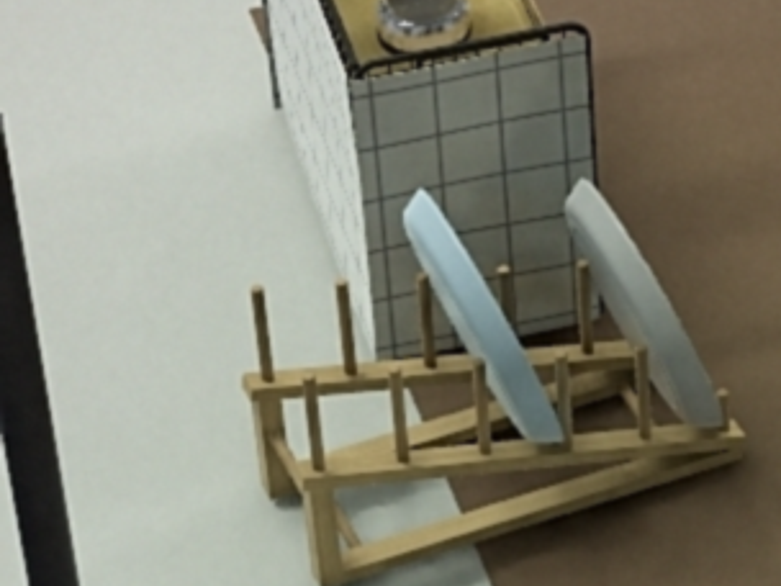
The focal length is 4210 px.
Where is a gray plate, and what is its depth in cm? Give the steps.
Pixel: (610, 248)
Endpoints: (573, 191), (707, 426)
Size in pixels = √((707 − 573)² + (426 − 191)²) = 271 px
Actual size ≈ 17.7 cm
Distance from the camera = focal length × actual size ÷ size in pixels = 4210 × 17.7 ÷ 271 = 275.0 cm
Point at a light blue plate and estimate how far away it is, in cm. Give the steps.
Pixel: (527, 417)
Endpoints: (411, 202), (547, 441)
Size in pixels = √((547 − 411)² + (441 − 202)²) = 275 px
Actual size ≈ 17.6 cm
Distance from the camera = focal length × actual size ÷ size in pixels = 4210 × 17.6 ÷ 275 = 269.4 cm
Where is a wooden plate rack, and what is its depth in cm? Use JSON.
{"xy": [440, 461], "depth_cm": 272.1}
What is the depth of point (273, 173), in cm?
308.2
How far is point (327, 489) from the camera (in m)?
2.69
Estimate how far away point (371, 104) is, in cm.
276.4
